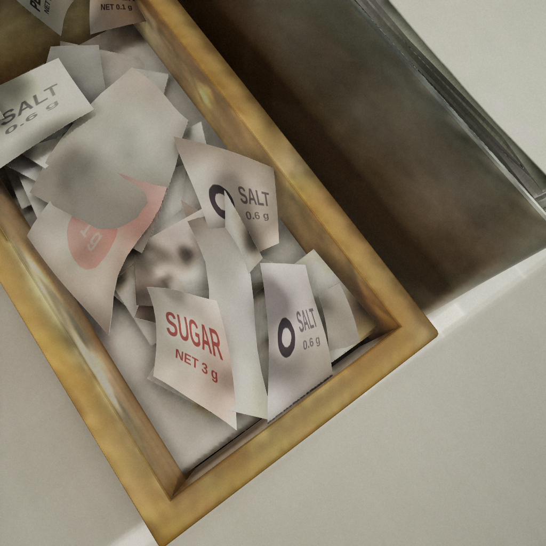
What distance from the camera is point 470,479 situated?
0.602 ft

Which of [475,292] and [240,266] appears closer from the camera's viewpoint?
[240,266]

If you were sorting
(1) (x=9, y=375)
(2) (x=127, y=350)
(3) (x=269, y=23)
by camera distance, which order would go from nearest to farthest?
(3) (x=269, y=23) < (2) (x=127, y=350) < (1) (x=9, y=375)

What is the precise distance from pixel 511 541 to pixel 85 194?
190 mm

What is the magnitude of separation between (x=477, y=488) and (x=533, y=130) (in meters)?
0.136

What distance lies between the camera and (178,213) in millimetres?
162

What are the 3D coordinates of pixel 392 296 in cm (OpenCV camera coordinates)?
(3.3, 0.6, 13.7)

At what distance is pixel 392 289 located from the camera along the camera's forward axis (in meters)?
0.138

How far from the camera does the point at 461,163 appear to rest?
10.1cm

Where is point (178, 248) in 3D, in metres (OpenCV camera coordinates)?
(-0.029, -0.008, 0.154)

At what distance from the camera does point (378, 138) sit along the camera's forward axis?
122mm

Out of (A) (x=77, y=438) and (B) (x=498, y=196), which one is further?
(A) (x=77, y=438)

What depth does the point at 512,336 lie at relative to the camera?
198mm

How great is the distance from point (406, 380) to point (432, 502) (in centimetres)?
4.4

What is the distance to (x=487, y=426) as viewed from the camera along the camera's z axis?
189mm

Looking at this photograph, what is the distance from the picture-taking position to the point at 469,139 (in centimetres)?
9.5

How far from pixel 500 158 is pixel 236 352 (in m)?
0.084
